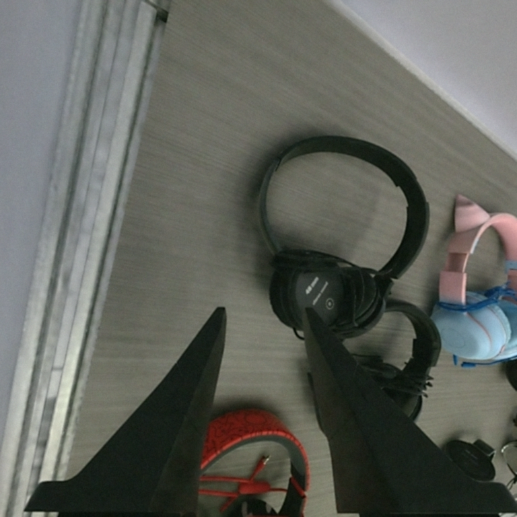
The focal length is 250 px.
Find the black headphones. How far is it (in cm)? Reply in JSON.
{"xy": [319, 285], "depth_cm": 20.6}
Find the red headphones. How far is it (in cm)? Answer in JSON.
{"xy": [246, 425], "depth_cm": 24.2}
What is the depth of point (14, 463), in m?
0.227
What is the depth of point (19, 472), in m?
0.240
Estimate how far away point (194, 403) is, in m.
0.078
